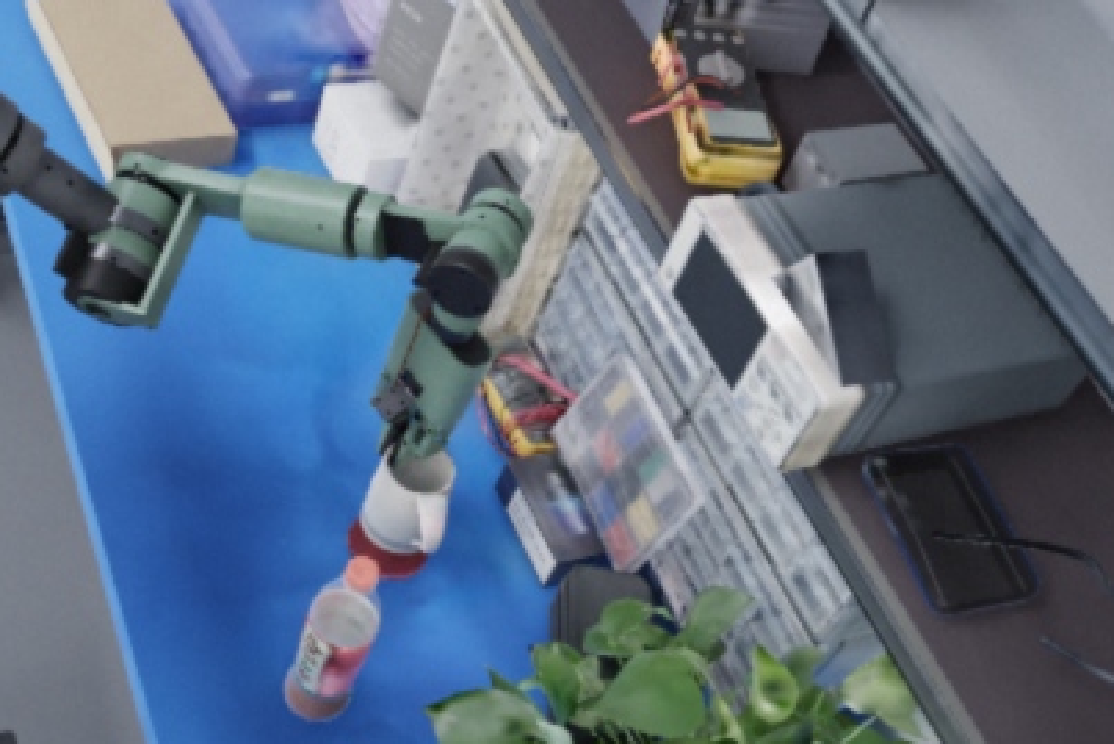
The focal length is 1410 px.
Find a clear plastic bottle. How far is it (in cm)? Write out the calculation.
Location: (344, 612)
Edges: (301, 635), (364, 662)
Size in the image = √((364 - 301)² + (662 - 635)²) = 69 px
Real size ≈ 6.2 cm
Depth = focal length × real size / size in the image = 1410 × 6.2 / 69 = 126.7 cm
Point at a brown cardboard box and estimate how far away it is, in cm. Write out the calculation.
Location: (92, 59)
Edges: (69, 104), (191, 47)
Size in the image = √((191 - 69)² + (104 - 47)²) = 135 px
Real size ≈ 17.8 cm
Depth = focal length × real size / size in the image = 1410 × 17.8 / 135 = 185.9 cm
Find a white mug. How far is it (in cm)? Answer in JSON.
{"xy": [421, 510], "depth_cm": 138.0}
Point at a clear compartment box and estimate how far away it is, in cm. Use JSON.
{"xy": [634, 460], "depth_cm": 148.3}
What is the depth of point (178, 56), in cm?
178.7
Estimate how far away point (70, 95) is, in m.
1.738
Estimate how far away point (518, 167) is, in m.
1.577
